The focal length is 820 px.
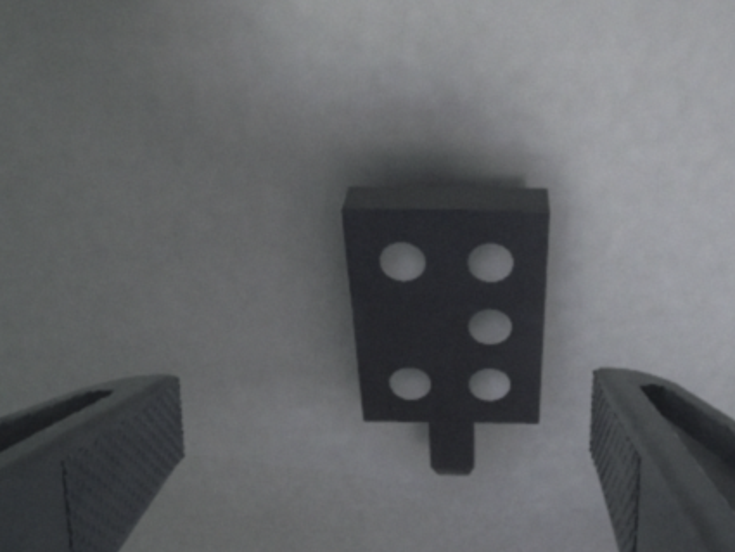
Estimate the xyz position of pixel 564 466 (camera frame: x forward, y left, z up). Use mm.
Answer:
(163, -40, -38)

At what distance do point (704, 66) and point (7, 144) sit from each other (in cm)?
10.6

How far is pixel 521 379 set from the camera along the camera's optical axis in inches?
5.21

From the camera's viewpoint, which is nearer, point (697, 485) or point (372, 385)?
point (697, 485)

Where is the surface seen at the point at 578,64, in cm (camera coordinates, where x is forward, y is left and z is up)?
(11.6, -3.1, 3.1)

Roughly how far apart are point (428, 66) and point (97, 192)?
0.188 feet

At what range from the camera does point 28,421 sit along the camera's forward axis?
0.269 feet

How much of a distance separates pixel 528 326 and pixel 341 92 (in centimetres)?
4.5

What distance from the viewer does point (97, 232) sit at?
142mm

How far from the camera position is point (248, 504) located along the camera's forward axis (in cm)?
17.8

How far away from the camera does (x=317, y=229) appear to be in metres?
0.138

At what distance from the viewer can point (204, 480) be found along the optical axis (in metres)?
0.175

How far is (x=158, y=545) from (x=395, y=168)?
0.351ft

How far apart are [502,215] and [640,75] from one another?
3.0cm

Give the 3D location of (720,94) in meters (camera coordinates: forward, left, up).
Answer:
(0.116, -0.052, 0.027)

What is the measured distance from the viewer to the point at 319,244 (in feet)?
0.457

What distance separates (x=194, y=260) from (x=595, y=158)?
0.226 ft

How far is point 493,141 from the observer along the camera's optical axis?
12.5 cm

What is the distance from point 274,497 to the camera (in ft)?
0.578
